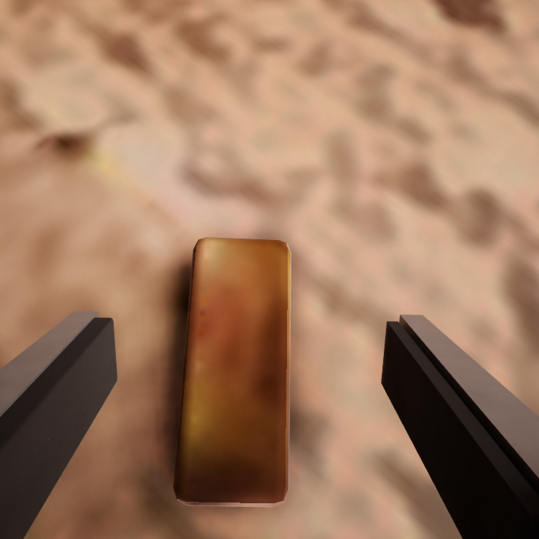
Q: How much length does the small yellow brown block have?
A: 5.2cm
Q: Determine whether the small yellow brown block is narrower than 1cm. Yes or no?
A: No
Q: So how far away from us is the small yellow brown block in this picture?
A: 8.8cm
